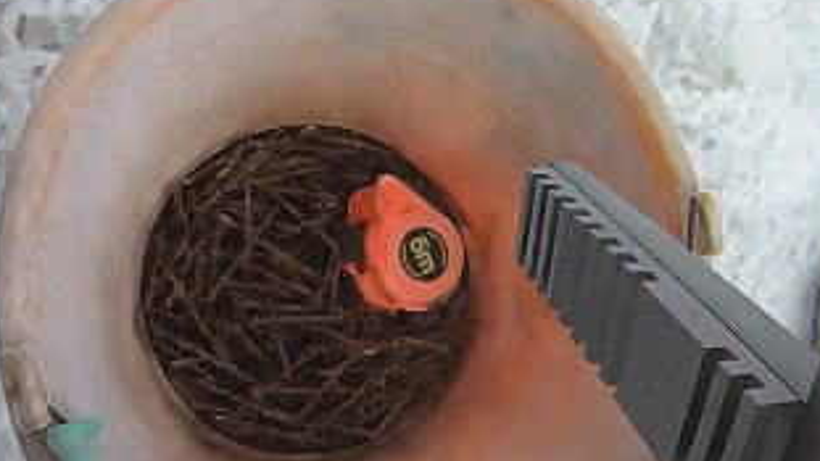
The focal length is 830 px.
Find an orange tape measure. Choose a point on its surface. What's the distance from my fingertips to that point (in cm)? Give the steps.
Where the fingertips would meet: pixel (245, 207), depth ≈ 9.9 cm
Orange tape measure: pixel (394, 246), depth ≈ 42.3 cm
Forward = object depth − fingertip depth = 42.3 − 9.9 = 32.4 cm
Right of the fingertips ≈ 5.4 cm
Down from the fingertips ≈ 1.8 cm
Straight-line distance = √(forward² + right² + down²) = √(32.4² + 5.4² + 1.8²) = 32.9 cm
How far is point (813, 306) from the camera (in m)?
0.521
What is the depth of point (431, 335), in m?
0.454
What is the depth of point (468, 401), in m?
0.430
